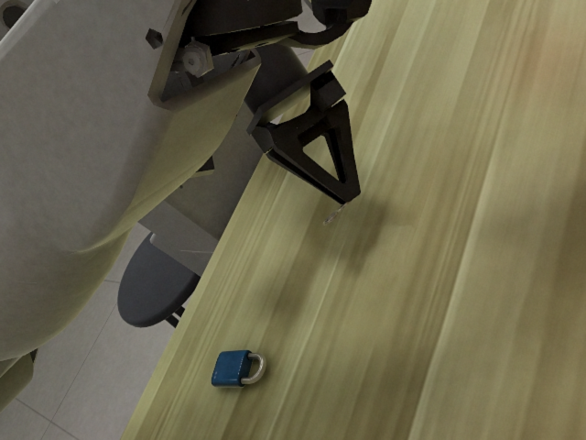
farther target (the spot at pixel (26, 128), the spot at pixel (571, 247)) ... The spot at pixel (571, 247).
the blue padlock at (230, 374) z distance from camera ... 52.1 centimeters.
depth at the spot at pixel (552, 86) ... 48.2 centimeters.
estimated depth of the spot at pixel (117, 193) ... 25.1 centimeters.
camera proximity the spot at pixel (49, 72) vs the spot at pixel (574, 61) ... The spot at pixel (49, 72).
